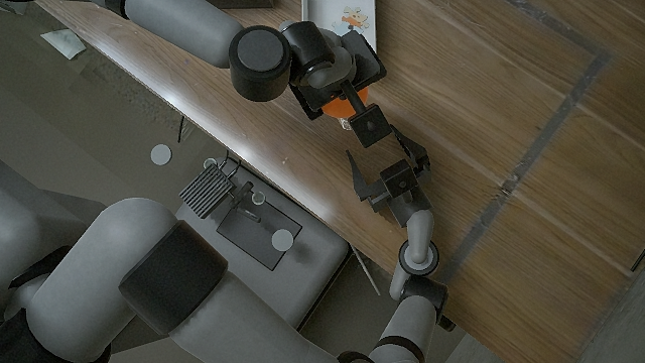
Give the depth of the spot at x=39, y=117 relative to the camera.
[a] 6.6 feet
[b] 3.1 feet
[a] 6.6 feet

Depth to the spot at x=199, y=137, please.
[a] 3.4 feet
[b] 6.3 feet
[b] 6.3 feet

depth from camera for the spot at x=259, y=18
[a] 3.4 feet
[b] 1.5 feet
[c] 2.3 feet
[a] 3.4 feet

